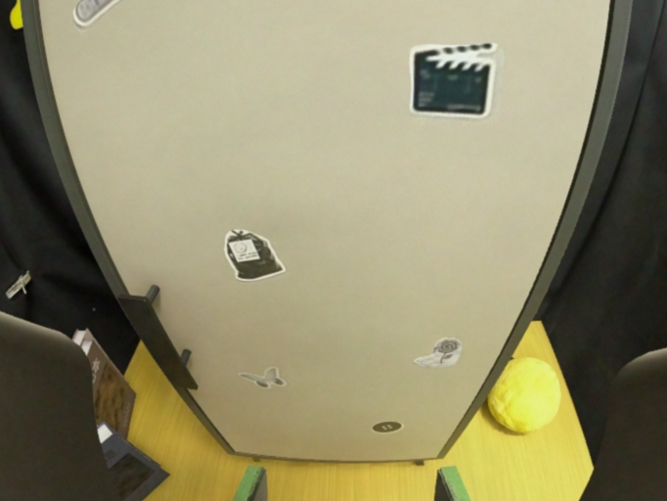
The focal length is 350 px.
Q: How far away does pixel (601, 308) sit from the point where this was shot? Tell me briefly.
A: About 999 mm.
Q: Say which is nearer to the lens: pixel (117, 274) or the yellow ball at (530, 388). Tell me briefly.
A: Pixel (117, 274) is nearer.
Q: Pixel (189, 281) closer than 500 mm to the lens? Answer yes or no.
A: Yes
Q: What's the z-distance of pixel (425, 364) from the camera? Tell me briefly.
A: 334 mm.
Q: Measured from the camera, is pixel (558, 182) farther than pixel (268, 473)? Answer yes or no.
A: No
